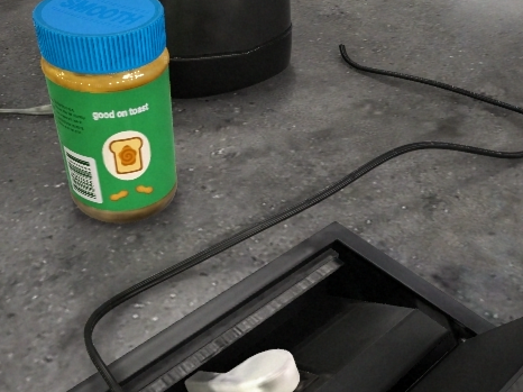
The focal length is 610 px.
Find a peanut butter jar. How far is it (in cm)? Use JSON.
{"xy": [122, 161], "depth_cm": 36.9}
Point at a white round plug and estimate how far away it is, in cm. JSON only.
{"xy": [264, 376], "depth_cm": 32.2}
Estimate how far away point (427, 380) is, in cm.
32.8
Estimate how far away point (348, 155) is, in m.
0.475
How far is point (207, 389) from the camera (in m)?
0.341
